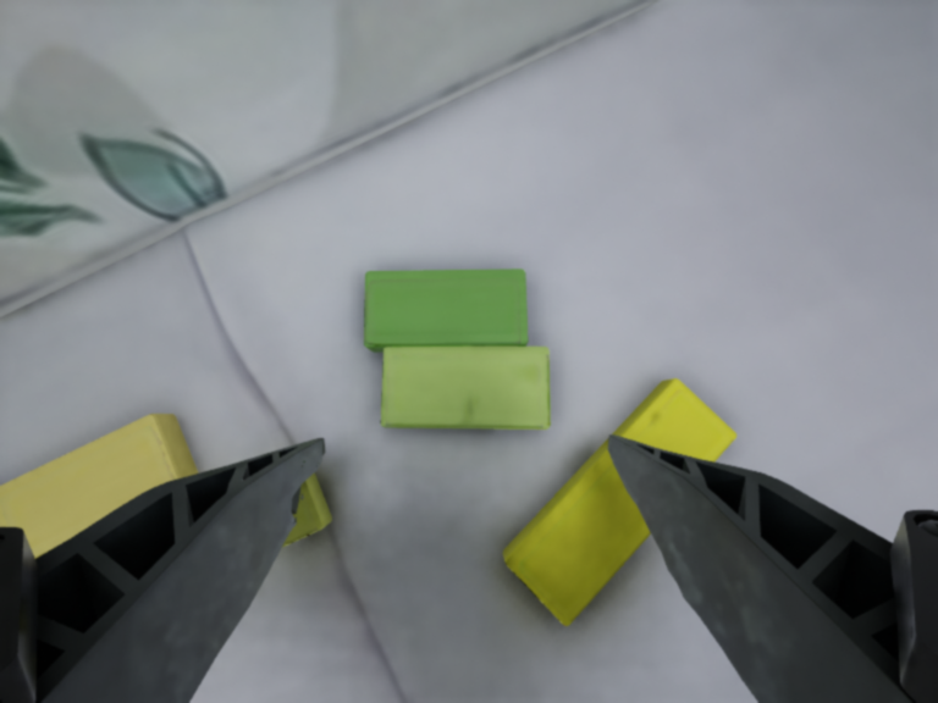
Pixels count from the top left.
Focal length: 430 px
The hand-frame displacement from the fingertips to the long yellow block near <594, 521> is 44 mm to the right, 41 mm down and 21 mm forward.
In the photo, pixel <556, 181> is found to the right of the gripper.
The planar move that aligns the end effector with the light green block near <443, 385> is 8 mm to the left and 2 mm up.
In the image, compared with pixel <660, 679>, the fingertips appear higher.
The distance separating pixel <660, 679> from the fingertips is 120 mm.
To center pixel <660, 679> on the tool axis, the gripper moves 69 mm to the right and 98 mm down.
